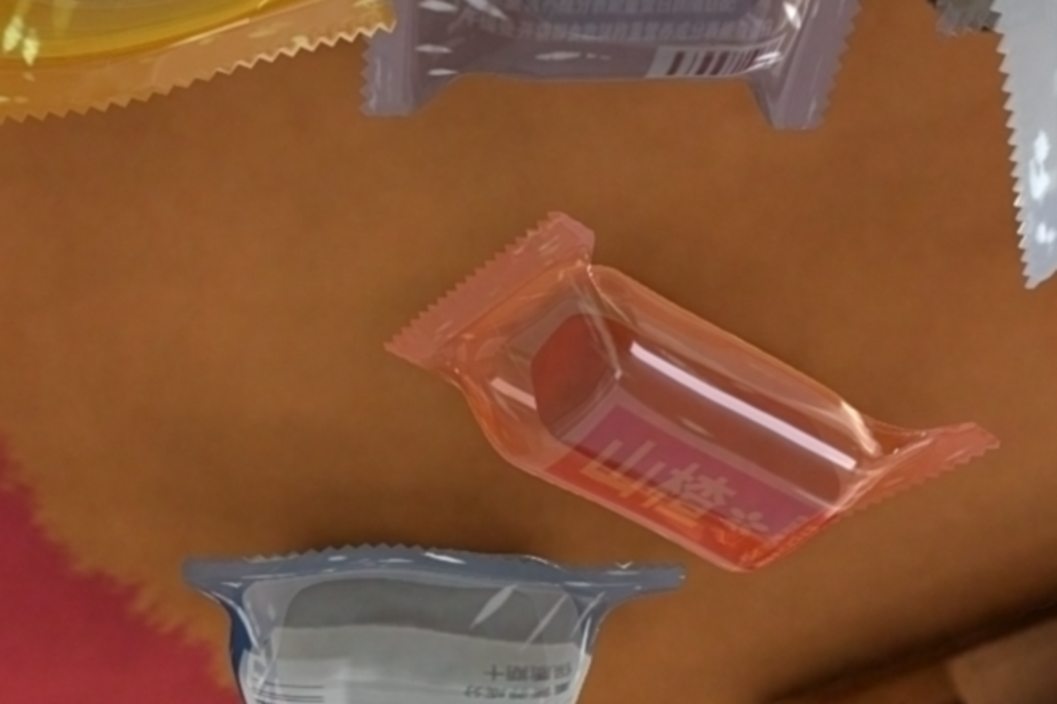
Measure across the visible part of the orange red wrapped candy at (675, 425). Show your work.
Actual size ≈ 2.9 cm
Opposite edges: (628, 518), (724, 330)
Apparent size = sqrt((724 - 628)^2 + (518 - 330)^2) = 211 px
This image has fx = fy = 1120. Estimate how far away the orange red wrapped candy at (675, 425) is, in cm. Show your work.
Distance from the camera = focal length * actual size / apparent size = 1120 * 2.9 / 211 = 15.4 cm
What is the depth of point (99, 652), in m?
0.196
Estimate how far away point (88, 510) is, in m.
0.178
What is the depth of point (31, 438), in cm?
16.9
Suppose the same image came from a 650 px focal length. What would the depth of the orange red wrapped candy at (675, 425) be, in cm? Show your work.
Distance from the camera = focal length * actual size / apparent size = 650 * 2.9 / 211 = 8.9 cm
